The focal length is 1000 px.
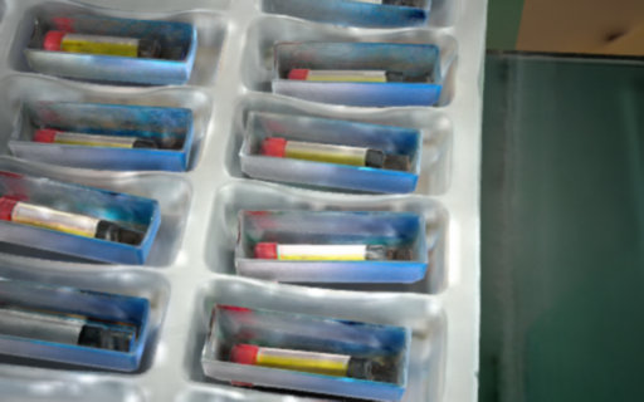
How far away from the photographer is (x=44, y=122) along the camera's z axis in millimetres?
471

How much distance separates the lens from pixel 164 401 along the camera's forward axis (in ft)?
1.241

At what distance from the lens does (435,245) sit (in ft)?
1.435

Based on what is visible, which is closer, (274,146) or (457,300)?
(457,300)

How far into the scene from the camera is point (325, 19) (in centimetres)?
50.9

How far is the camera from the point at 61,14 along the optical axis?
49.3 cm

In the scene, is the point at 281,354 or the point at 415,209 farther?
the point at 415,209

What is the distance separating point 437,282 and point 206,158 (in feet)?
0.375

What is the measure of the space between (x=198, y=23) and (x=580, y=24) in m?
0.713

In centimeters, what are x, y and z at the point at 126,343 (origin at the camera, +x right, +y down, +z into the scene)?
(-7.8, 5.7, 40.2)

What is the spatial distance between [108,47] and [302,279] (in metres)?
0.156

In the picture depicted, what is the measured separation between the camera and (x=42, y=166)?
1.463 ft

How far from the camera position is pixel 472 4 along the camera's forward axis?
497mm

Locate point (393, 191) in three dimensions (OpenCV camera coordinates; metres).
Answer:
(0.032, -0.004, 0.453)

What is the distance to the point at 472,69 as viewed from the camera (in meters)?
0.474

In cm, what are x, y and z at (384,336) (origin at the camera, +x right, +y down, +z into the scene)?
(2.5, 5.4, 40.1)

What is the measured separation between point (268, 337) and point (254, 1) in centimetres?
17.8

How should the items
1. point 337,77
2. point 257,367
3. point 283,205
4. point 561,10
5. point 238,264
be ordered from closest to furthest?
1. point 257,367
2. point 238,264
3. point 283,205
4. point 337,77
5. point 561,10

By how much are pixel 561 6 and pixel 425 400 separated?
83.5 cm

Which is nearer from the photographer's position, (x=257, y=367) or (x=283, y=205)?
(x=257, y=367)

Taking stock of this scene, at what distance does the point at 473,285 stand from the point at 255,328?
3.56 inches

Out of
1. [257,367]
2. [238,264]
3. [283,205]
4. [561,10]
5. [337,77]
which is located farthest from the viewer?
[561,10]

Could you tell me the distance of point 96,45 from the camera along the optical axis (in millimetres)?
487
